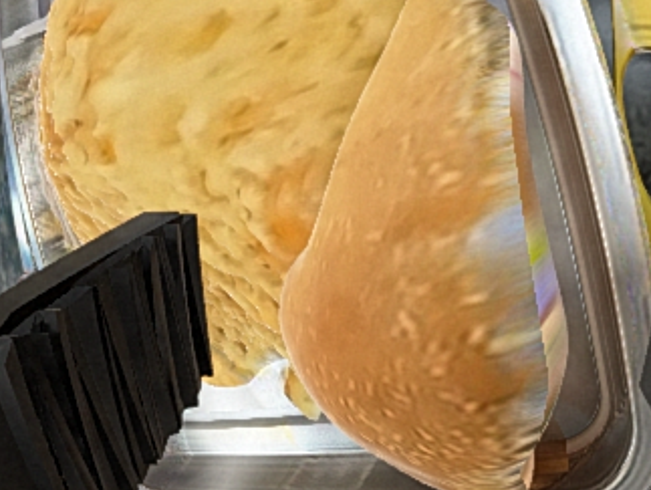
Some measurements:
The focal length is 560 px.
Does the spot at 339,442 appear closer to the camera than the bread roll at 430,154 in this picture? True or false?
Answer:
False.
Is the spot at 244,136 more than 9 cm from where the picture was taken? True or false?
Answer:
True.
How far is the spot at 267,261 from me, looking through this camera? In cm, please. Leave out the unit.
Answer:
17.8
How far apart are the spot at 244,136 and the bread roll at 430,154 in real space, point to point? In cm, please. Leave out the unit.
Answer:
6.9
Report the point-to-point distance between the spot at 339,442 and the spot at 639,249. In cm, please. Leave out the unit.
Answer:
14.3
Please give distance of the spot at 190,130 from the spot at 267,261. In cm, please. Leave out the unit.
Answer:
4.8
Depth estimate for the spot at 402,222, please. In cm, please. Leave out the unit.
Answer:
12.0
Between the spot at 168,140 and the spot at 402,222, what's the distance? In cm, please. Leave out the unit.
Answer:
8.9
